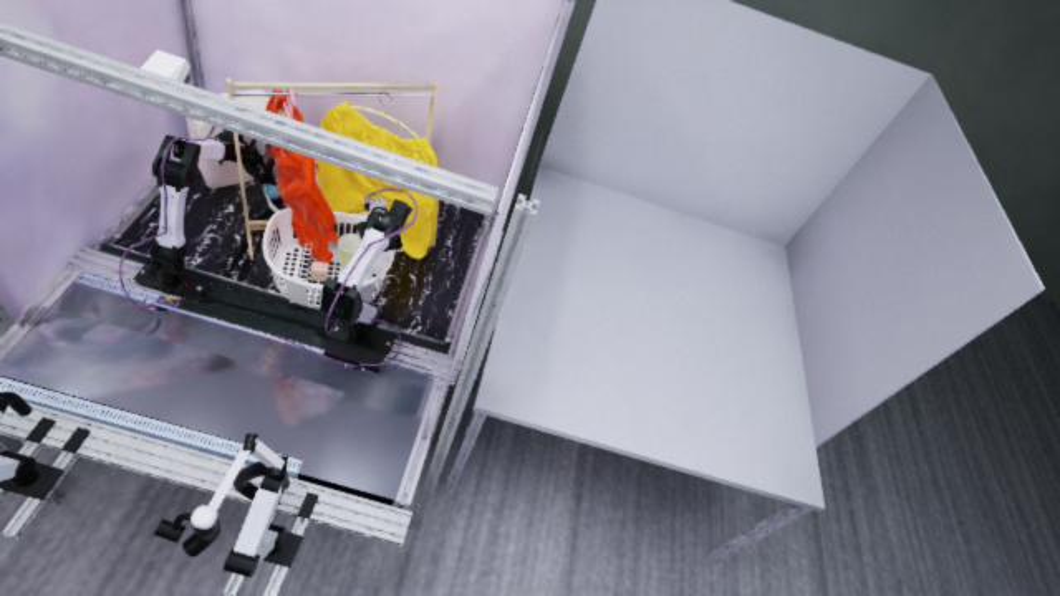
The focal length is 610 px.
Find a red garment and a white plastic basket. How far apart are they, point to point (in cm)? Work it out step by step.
Red garment: at (300, 169), depth: about 183.8 cm
White plastic basket: at (277, 219), depth: about 202.3 cm
Offset across the image: about 19.3 cm
Depth offset = 202.3 - 183.8 = 18.5 cm
Straight-line distance = sqrt(offset across the image^2 + depth offset^2) = sqrt(19.3^2 + 18.5^2) = 26.7 cm
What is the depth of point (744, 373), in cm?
235.7
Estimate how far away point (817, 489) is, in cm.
211.4
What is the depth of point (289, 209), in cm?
203.8
